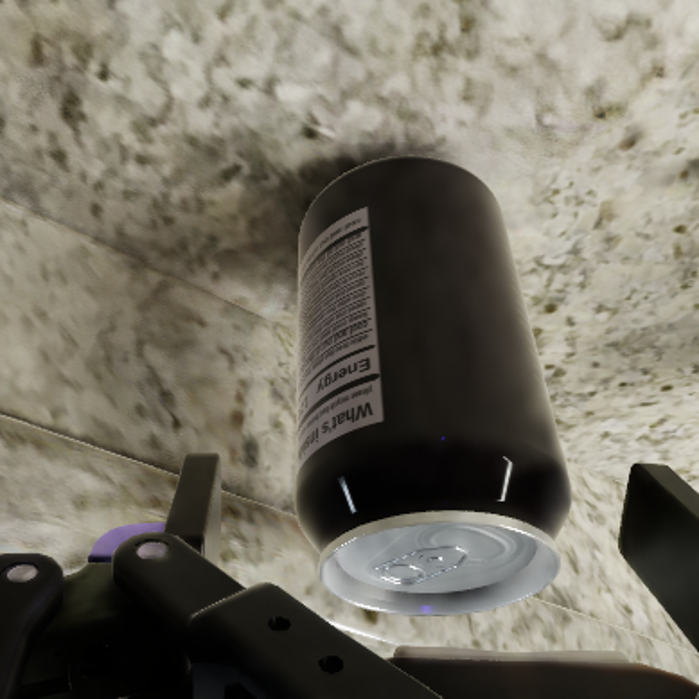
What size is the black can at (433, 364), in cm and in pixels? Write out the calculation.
Physical size: about 12.6 cm
Edge pixels: (433, 158), (433, 616)
Size in pixels = 616 - 158 = 458 px
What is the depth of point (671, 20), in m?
0.190
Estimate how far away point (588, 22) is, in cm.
19.1
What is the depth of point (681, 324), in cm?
28.0
